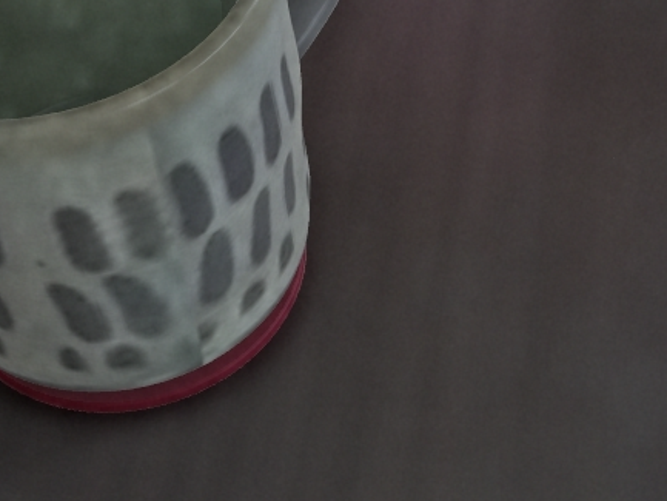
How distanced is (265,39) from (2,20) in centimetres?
9.6

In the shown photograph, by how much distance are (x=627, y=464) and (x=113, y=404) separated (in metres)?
0.116

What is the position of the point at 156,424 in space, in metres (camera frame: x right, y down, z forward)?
(-0.041, 0.040, 0.334)

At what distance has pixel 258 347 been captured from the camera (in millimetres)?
342

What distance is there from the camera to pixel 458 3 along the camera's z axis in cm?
41.4

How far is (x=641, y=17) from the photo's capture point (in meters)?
0.405

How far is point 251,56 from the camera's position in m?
0.283

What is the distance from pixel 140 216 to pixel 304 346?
0.073m

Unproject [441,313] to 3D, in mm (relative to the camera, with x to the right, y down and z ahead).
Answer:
(26, 15, 348)

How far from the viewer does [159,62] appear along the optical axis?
1.228 ft

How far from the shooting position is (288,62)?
306 mm

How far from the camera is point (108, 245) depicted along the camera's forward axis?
0.946ft

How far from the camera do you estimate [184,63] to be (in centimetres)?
26.9
